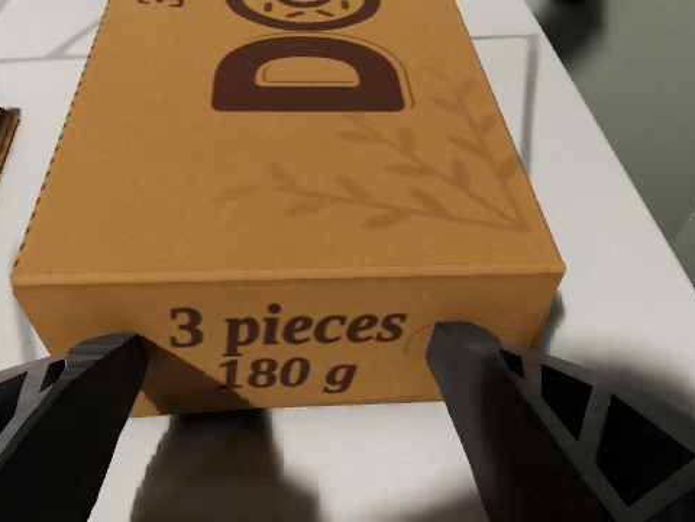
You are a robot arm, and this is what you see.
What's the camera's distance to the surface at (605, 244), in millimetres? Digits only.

183

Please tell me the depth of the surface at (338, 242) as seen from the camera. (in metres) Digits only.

0.109

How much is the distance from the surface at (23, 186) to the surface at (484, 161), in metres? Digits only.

0.142

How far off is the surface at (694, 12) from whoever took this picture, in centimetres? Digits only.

72.3

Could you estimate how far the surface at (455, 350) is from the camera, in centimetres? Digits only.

10.8

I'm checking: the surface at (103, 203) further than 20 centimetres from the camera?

No.

